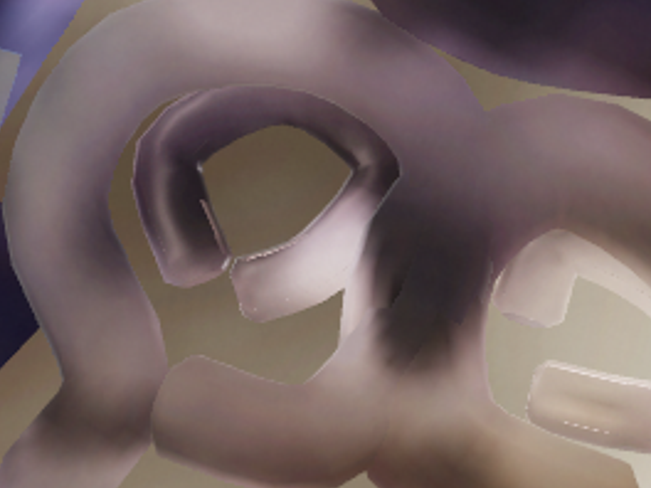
Prompt: I need to know: is point (627, 67) over 25 cm from the camera? Reply YES or NO.
Response: NO

Prompt: how far is it point (117, 242) to point (149, 432)
Response: Looks like 2 cm.

Prompt: Tell me the distance from the camera to point (149, 432).
Response: Roughly 14 cm.

Prompt: Report the depth value at point (270, 331).
Response: It's 16 cm away.

Prompt: What depth does the camera see point (425, 181) at?
Response: Point (425, 181) sits about 15 cm away.

